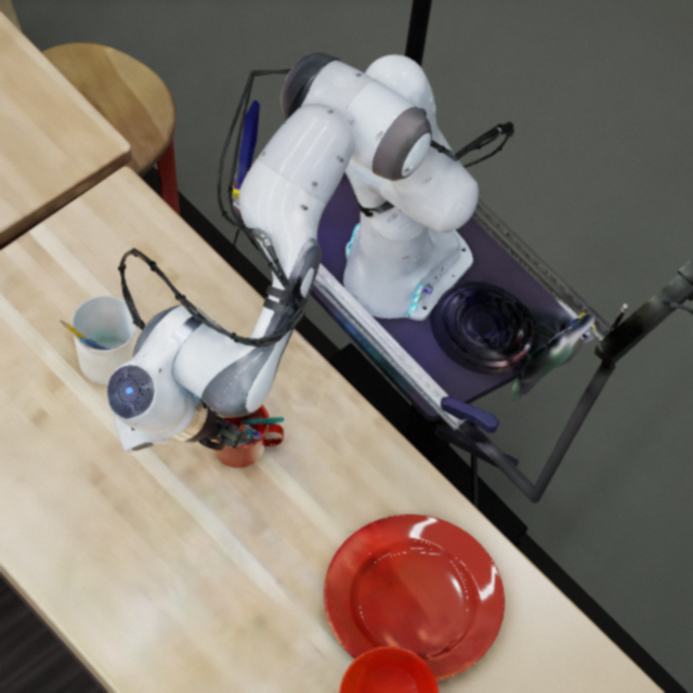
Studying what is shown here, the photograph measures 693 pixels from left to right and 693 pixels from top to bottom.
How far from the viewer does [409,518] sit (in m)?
3.142

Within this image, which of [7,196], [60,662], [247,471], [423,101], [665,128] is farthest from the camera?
[665,128]

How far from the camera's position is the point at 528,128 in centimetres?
473.4

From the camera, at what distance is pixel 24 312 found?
3304mm

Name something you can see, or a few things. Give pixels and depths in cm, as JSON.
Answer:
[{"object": "red plate", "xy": [410, 603], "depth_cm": 309.4}]

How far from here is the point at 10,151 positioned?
345.6cm

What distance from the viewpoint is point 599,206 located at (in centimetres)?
464.0

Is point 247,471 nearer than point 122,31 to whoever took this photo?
Yes

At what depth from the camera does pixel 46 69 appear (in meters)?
3.544

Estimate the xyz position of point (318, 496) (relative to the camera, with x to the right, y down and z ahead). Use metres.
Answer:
(-0.042, 0.226, 3.177)

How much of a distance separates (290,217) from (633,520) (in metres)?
1.738

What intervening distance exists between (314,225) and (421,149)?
0.608 feet

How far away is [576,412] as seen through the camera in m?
3.092

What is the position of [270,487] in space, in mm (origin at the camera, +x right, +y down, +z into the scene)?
(-115, 213, 3179)

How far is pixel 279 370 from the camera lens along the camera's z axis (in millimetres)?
3283

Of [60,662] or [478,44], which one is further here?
[478,44]

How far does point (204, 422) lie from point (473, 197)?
22.22 inches

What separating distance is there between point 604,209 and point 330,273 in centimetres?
130.9
